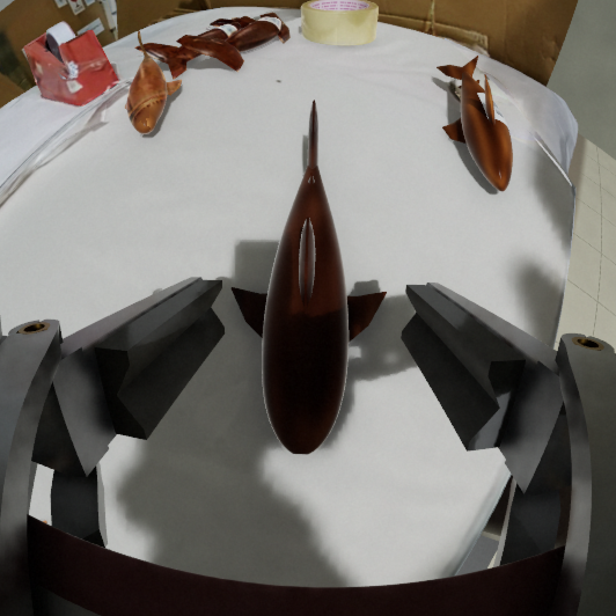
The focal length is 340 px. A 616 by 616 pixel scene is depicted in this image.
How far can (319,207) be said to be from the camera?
0.522 feet

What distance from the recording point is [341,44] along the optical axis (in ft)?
1.098

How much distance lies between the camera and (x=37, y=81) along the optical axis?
29.7 cm

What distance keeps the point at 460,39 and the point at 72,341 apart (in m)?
0.612

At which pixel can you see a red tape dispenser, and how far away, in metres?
[70,72], 0.277 metres

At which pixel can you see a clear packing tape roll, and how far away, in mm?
[359,28], 316 mm

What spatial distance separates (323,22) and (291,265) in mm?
377

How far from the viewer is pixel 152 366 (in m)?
0.069

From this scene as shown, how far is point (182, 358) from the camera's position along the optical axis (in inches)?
3.21

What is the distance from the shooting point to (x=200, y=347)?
0.093 m

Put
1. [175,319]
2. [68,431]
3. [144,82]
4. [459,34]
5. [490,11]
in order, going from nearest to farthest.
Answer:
1. [68,431]
2. [175,319]
3. [144,82]
4. [490,11]
5. [459,34]

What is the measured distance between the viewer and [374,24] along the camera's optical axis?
0.324 m

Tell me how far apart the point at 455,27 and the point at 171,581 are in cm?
62.3

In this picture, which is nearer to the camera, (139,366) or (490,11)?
(139,366)

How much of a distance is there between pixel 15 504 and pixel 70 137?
1.291ft

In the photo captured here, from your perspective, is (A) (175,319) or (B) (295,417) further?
(B) (295,417)

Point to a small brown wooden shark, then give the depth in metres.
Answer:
(141, 104), 0.229 metres

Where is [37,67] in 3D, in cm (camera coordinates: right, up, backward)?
(-37.8, 33.0, -27.2)

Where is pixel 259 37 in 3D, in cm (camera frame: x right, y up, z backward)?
(-5.9, 33.2, -31.8)

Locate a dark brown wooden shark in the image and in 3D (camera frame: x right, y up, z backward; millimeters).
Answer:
[305,287], at (-1, 8, -126)

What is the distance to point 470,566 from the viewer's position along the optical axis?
0.600 metres
